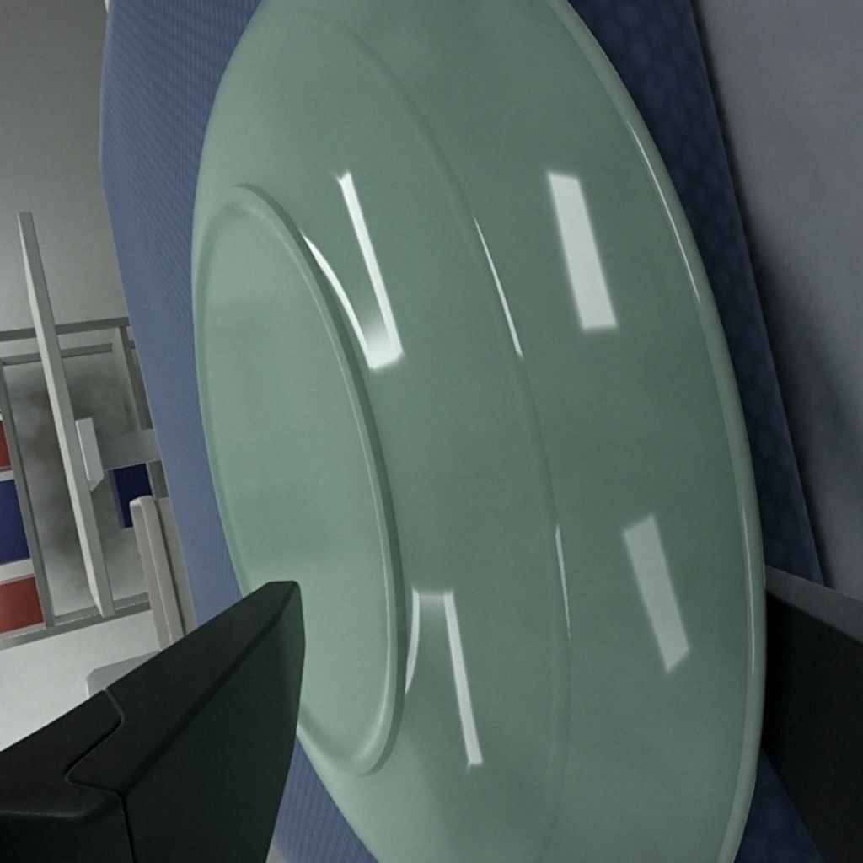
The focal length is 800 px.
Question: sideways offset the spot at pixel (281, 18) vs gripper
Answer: 33 millimeters left

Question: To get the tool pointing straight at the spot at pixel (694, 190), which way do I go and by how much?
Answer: 30 millimeters right; 54 millimeters up

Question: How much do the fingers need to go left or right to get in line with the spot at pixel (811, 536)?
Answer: 51 millimeters right

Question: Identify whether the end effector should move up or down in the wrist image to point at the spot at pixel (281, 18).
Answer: up

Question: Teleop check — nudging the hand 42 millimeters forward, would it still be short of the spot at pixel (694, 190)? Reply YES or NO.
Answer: NO

